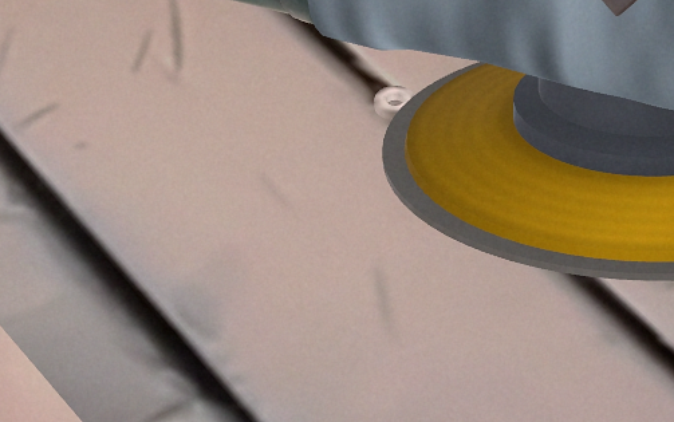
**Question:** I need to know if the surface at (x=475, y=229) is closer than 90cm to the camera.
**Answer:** yes

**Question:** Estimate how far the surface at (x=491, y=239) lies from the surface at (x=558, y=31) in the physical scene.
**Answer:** about 4.1cm

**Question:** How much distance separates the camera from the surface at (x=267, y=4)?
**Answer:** about 51.3cm

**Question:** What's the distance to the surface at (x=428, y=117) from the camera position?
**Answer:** about 51.2cm

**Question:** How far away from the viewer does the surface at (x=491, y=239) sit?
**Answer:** about 47.0cm

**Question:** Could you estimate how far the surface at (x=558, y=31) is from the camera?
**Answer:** about 47.0cm

